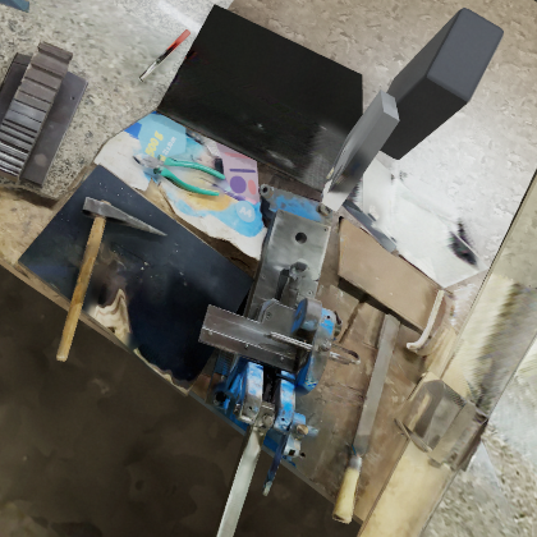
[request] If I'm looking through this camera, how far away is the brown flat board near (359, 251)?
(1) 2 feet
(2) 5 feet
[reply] 2
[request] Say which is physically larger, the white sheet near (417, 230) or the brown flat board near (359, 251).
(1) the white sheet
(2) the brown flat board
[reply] 1
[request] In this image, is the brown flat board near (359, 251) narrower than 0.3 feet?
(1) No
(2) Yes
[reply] 2
